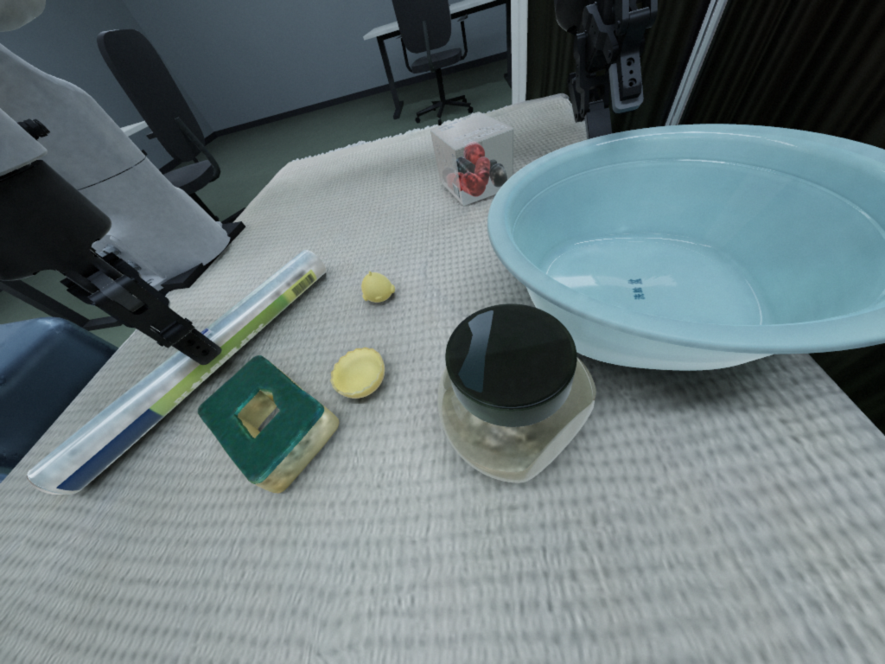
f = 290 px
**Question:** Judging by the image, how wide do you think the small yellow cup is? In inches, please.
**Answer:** I'd estimate 1.9 in.

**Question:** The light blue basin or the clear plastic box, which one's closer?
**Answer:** Should be the light blue basin.

